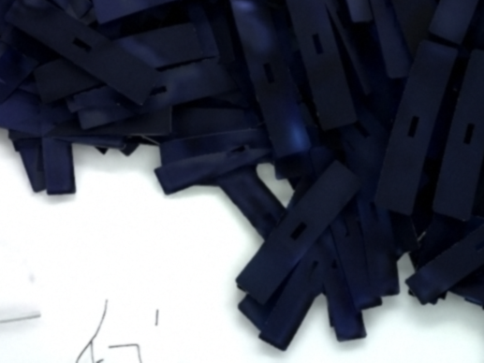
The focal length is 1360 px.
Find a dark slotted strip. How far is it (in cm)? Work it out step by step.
Position in the image: (439, 61)
Edge pixels: (391, 210), (438, 44)
Size in the image = √((438 - 391)² + (210 - 44)²) = 173 px
Physical size ≈ 9.8 cm
Distance from the camera = focal length × physical size / size in the image = 1360 × 9.8 / 173 = 77.0 cm
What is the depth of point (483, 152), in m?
0.767
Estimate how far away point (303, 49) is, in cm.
78.0
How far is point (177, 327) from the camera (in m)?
0.772
